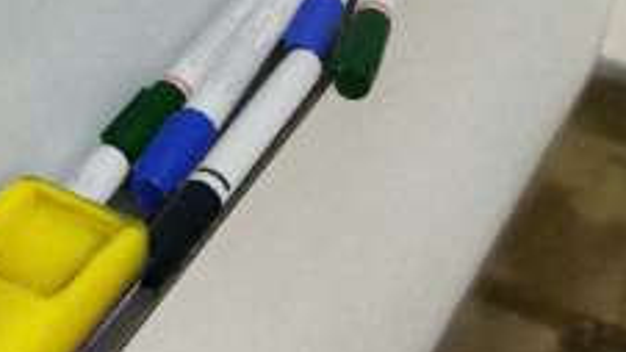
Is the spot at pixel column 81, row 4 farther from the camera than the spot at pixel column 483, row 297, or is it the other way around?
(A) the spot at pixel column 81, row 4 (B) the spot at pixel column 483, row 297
B
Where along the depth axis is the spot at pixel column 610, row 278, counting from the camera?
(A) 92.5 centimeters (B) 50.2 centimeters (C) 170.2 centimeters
C
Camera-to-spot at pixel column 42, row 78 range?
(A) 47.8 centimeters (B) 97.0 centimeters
A
